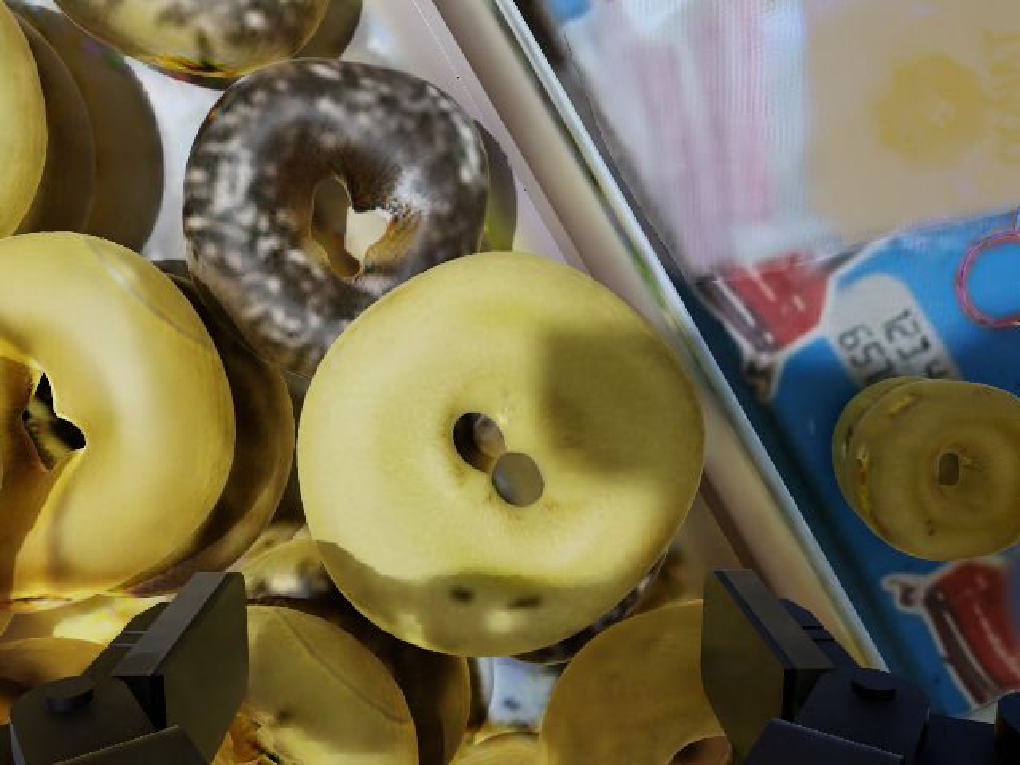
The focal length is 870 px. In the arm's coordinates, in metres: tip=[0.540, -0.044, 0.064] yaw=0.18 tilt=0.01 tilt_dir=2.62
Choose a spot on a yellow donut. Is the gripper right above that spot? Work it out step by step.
Yellow donut: at (510, 579)
Going straight down, the gripper lands at: (477, 567)
Gap right in the picture ≈ 0.007 m
Gap up in the picture ≈ -0.002 m
Picture right, in the arm's axes = (cos(yaw), sin(yaw)) = (cos(0.18), sin(0.18)) = (0.984, 0.179)
Picture up, in the arm's axes = (-sin(yaw), cos(yaw)) = (-0.179, 0.984)
Move = gap right × picture right + gap up × picture up = 0.007 × (0.984, 0.179) + (-0.002) × (-0.179, 0.984) = (0.007, -0.001) m
Target = tip + move = (0.540, -0.044) + (0.007, -0.001) = (0.547, -0.045) m
Distance to move = √(0.007² + (-0.001)²) = 0.007 m
Lined up (within 0.02 m)? 0.007 < 0.02, so yes
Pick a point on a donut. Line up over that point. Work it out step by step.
Donut: at (333, 128)
Going straight down, the gripper lands at: (477, 567)
Gap right in the picture ≈ -0.030 m
Gap up in the picture ≈ 0.086 m
Picture right, in the arm's axes = (cos(yaw), sin(yaw)) = (cos(0.18), sin(0.18)) = (0.984, 0.179)
Picture up, in the arm's axes = (-sin(yaw), cos(yaw)) = (-0.179, 0.984)
Move = gap right × picture right + gap up × picture up = -0.030 × (0.984, 0.179) + 0.086 × (-0.179, 0.984) = (-0.045, 0.079) m
Target = tip + move = (0.540, -0.044) + (-0.045, 0.079) = (0.495, 0.035) m
Distance to move = √((-0.045)² + 0.079²) = 0.091 m
Already lined up (within 0.02 m)? 0.091 ≥ 0.02, so no
